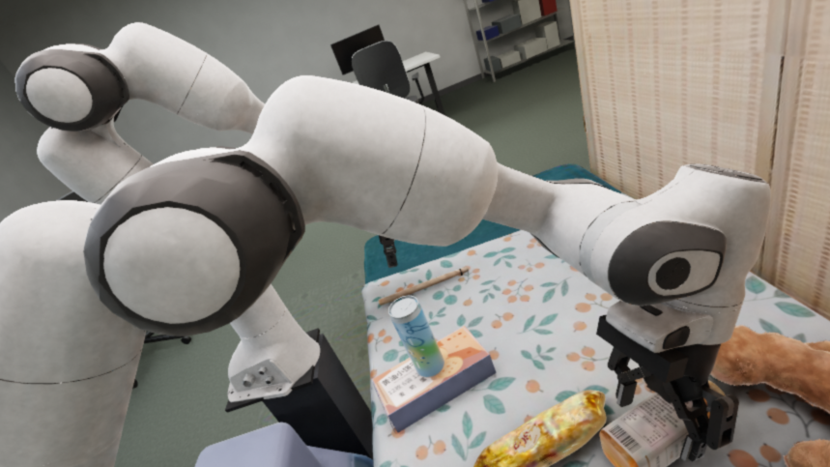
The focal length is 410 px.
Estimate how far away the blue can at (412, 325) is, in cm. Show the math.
Physical size ≈ 15.0 cm
Opposite edges: (399, 297), (435, 375)
Size in the image = sqrt((435 - 399)^2 + (375 - 297)^2) = 86 px
Depth = focal length * physical size / size in the image = 410 * 15.0 / 86 = 71.5 cm
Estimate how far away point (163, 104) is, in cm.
63.0
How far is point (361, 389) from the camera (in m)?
1.809
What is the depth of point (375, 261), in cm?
120.1
